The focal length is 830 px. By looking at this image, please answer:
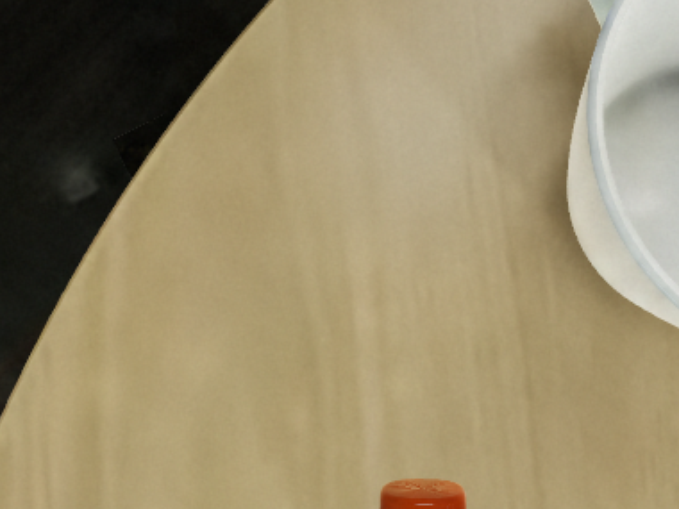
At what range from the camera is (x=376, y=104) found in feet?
0.80

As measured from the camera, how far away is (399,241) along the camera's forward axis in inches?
9.42

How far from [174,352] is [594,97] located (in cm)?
14.5

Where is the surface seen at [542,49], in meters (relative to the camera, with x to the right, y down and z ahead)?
(0.060, -0.061, 0.240)

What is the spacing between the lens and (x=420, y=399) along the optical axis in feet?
0.77

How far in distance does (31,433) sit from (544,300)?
0.15m

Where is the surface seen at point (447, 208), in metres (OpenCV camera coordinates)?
(0.032, -0.014, 0.239)

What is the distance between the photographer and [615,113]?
229mm

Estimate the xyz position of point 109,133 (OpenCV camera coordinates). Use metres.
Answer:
(-0.274, -0.147, 1.005)

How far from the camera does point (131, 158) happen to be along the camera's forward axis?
3.007ft

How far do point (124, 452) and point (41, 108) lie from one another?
861mm

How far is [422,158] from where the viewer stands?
0.24 meters

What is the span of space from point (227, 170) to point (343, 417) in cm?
7.9

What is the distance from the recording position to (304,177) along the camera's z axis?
24.4cm

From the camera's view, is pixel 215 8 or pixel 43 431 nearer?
pixel 43 431

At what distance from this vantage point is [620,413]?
0.23 meters

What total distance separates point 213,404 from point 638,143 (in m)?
0.14

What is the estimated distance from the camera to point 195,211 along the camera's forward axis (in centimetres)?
24.6
